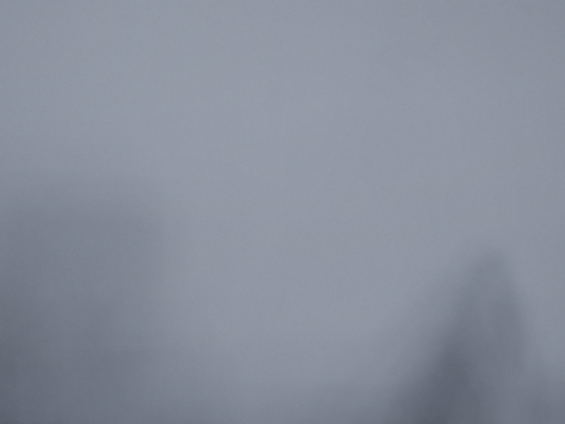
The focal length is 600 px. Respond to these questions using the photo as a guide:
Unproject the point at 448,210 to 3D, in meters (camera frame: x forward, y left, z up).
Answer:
(0.107, -0.030, 0.000)

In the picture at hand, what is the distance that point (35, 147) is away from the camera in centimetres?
10.8

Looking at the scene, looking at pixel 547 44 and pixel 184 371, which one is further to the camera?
pixel 547 44

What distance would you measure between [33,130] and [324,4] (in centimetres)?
6.1

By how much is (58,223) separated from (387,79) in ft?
0.217

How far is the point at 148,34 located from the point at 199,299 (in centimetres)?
5.2

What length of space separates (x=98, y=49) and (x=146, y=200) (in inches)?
1.26

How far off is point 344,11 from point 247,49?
0.069 feet

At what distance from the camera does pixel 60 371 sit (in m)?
0.097

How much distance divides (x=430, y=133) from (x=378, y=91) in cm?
1.3

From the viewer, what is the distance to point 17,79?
0.366 feet

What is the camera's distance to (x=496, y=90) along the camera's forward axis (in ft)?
0.376

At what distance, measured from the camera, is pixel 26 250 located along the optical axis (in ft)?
0.336

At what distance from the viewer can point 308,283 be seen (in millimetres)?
103

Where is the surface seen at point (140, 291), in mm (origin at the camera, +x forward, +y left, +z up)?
(101, 24, -13)

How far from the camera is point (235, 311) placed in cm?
10.1

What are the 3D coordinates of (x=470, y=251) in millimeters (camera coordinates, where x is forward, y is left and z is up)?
(106, -33, -7)

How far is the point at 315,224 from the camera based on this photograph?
10.6 cm

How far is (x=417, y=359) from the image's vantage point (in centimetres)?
10.0
